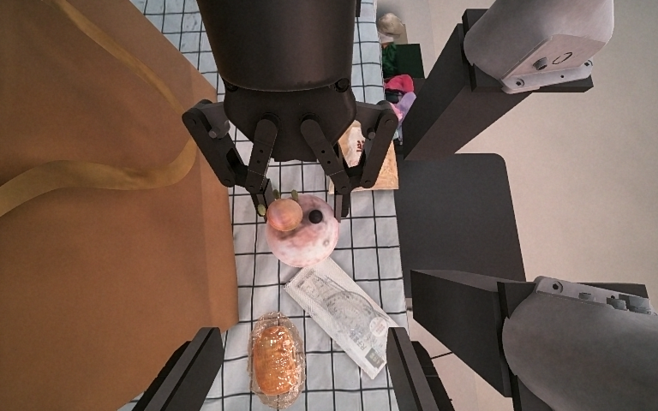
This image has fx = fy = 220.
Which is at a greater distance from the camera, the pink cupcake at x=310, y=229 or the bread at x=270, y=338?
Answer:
The bread.
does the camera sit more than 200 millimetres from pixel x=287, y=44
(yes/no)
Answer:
No.
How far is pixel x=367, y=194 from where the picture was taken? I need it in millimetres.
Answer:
Approx. 356 millimetres.
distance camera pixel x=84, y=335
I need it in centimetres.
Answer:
Approx. 14.8 centimetres.
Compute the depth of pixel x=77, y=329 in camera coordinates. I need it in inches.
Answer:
Approx. 5.7 inches.
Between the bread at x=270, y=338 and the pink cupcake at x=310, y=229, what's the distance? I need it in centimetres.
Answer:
Approx. 18.5 centimetres.
